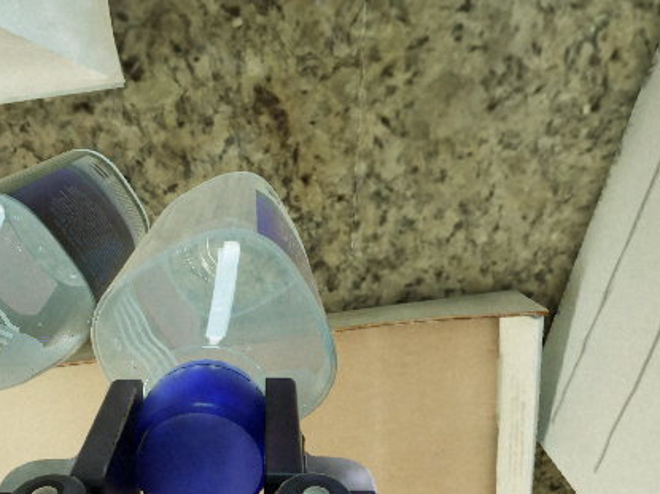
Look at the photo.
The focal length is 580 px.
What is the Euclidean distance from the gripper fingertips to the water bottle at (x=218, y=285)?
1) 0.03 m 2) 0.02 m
1
